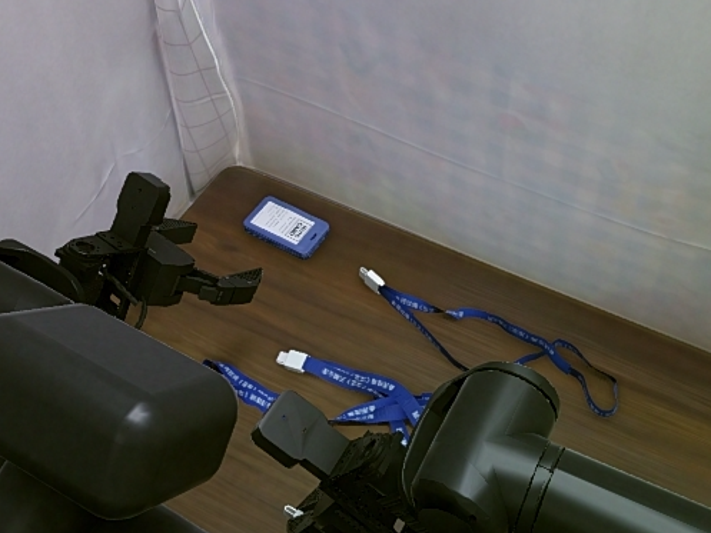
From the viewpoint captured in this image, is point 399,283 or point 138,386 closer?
point 138,386

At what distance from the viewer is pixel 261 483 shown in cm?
120.0

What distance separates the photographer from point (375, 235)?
144.1cm

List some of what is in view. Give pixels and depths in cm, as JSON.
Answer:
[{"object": "blue badge holder", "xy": [289, 219], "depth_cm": 143.9}]

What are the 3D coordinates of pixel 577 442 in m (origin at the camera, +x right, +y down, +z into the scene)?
(0.277, 0.219, 1.228)

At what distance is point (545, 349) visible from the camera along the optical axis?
1299 millimetres

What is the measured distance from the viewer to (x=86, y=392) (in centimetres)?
55.1

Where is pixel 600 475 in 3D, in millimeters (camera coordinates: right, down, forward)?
(170, 145, 685)

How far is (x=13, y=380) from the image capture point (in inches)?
22.22

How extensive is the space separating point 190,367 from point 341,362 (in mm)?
703

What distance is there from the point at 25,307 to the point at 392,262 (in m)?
0.593

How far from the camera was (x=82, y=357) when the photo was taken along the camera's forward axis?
1.871ft

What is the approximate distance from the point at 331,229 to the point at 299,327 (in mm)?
179

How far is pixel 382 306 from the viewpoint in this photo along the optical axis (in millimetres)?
1361

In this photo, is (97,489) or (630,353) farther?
(630,353)

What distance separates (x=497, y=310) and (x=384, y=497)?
1.968 feet

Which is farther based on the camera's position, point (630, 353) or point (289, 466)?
point (630, 353)

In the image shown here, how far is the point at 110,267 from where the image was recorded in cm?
111.5
